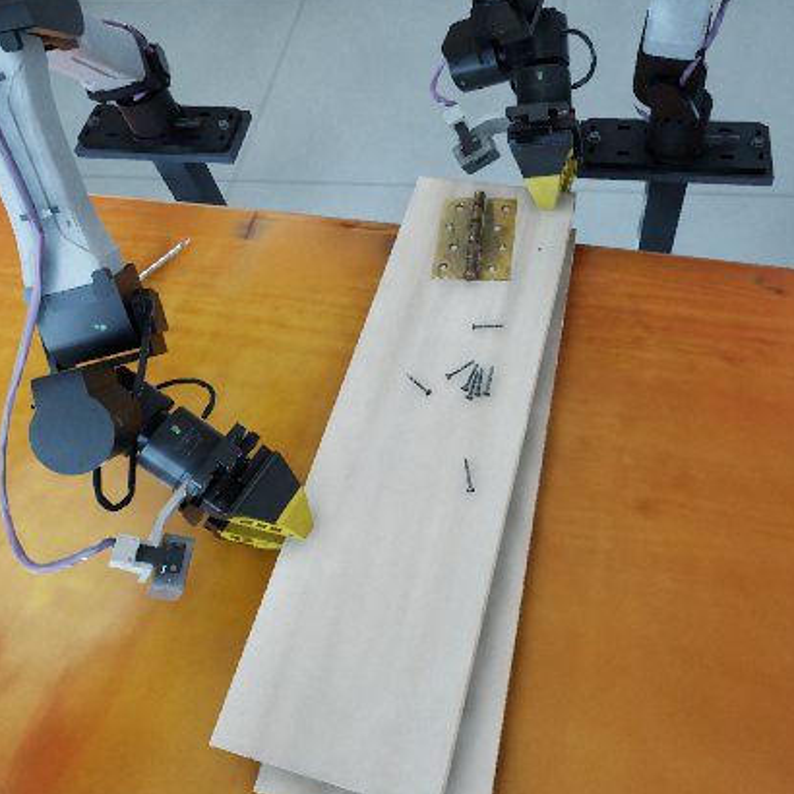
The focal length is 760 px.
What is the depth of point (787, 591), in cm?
61.0
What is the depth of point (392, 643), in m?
0.562
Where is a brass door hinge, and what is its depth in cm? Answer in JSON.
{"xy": [467, 256], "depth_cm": 73.4}
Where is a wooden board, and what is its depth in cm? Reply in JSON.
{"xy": [328, 692], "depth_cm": 54.9}
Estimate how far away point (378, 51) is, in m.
2.189
